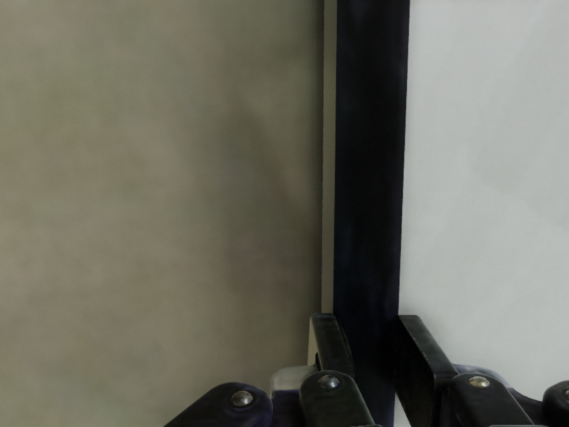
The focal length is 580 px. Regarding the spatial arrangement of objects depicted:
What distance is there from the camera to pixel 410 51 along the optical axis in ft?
0.500

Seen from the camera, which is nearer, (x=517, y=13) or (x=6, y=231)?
(x=517, y=13)

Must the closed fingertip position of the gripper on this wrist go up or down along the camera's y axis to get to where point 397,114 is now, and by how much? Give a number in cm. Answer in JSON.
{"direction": "up", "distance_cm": 6.4}

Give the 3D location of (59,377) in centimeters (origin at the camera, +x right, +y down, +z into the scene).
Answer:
(-7.3, 5.3, 18.8)

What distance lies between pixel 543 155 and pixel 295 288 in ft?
0.276

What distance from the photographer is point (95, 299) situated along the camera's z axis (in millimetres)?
184

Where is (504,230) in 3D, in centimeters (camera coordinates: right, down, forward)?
(6.2, 0.5, 16.6)

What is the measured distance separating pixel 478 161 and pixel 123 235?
0.353 ft

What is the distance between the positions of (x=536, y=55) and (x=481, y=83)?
0.054 ft

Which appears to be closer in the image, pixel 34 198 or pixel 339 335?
pixel 339 335

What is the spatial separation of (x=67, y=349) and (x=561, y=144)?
0.161 m

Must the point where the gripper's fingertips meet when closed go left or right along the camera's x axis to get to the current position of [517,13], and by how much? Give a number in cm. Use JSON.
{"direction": "right", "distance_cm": 3.8}

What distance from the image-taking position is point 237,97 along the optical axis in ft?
0.576

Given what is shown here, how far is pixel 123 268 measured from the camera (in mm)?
183

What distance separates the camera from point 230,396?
0.116m

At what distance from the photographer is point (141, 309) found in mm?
186

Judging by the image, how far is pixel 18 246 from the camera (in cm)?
17.8

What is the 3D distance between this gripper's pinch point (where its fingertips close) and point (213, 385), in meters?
0.057

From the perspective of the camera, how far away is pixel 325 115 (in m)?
0.163

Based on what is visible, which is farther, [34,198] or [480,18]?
[34,198]

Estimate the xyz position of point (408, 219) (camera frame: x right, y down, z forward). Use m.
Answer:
(0.034, 0.002, 0.162)

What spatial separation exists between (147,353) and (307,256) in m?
0.061

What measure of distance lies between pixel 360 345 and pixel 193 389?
6.3cm

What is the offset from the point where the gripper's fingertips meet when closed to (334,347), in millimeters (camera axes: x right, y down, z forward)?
(-11, -5, -26)

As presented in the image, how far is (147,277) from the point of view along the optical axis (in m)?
0.184
